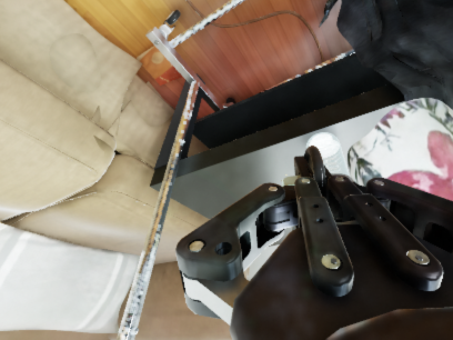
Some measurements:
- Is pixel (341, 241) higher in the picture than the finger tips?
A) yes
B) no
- B)
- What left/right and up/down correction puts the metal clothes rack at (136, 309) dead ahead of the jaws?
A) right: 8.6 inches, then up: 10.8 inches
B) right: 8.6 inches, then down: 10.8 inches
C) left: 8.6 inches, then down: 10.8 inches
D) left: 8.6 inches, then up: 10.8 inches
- C)
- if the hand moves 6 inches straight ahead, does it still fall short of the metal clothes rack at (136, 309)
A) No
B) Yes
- A)
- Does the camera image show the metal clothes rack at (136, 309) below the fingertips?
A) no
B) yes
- B)
